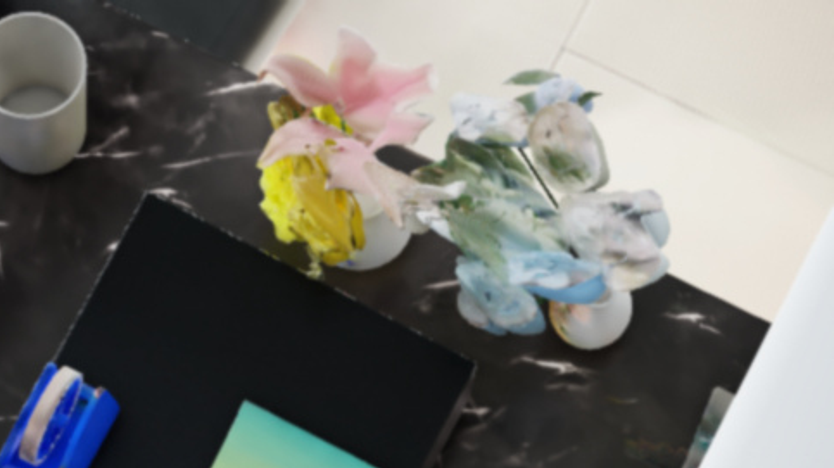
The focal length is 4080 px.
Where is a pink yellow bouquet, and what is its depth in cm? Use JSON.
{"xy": [341, 139], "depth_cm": 346.2}
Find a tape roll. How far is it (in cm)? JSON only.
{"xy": [52, 411], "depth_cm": 337.3}
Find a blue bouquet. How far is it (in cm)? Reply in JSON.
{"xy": [605, 237], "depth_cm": 341.1}
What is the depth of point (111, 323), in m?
3.504
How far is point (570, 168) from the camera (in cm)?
343.7
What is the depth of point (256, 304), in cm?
350.8
